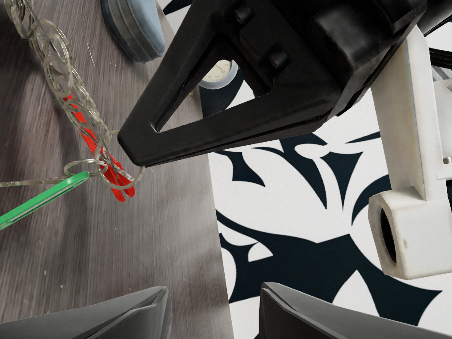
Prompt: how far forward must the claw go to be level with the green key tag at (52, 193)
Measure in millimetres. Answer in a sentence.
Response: The gripper's remaining advance to be level with the green key tag at (52, 193) is 89 mm.

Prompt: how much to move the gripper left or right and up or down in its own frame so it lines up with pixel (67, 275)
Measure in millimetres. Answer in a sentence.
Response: The in-plane displacement from the gripper axis to pixel (67, 275) amounts to 86 mm to the left and 62 mm down.

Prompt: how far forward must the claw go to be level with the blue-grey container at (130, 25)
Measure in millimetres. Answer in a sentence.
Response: The gripper's remaining advance to be level with the blue-grey container at (130, 25) is 413 mm.

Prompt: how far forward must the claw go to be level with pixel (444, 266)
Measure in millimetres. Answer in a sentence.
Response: The gripper's remaining advance to be level with pixel (444, 266) is 54 mm.

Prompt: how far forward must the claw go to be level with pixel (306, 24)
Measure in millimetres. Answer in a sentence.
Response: The gripper's remaining advance to be level with pixel (306, 24) is 76 mm.

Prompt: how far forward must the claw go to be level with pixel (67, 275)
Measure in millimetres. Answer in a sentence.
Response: The gripper's remaining advance to be level with pixel (67, 275) is 148 mm.

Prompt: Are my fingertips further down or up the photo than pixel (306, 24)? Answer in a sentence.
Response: In the photo, the fingertips appear further down.

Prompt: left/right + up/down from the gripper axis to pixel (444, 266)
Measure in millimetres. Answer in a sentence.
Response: The in-plane displacement from the gripper axis to pixel (444, 266) amounts to 75 mm to the right and 13 mm down.

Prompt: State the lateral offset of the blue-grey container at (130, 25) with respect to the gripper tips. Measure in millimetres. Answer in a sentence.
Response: The side offset from the fingertips to the blue-grey container at (130, 25) works out to 97 mm to the left.

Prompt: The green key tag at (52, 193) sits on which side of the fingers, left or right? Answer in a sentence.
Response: Relative to the end effector, the green key tag at (52, 193) falls on the left.

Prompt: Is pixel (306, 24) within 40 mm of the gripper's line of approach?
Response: No.

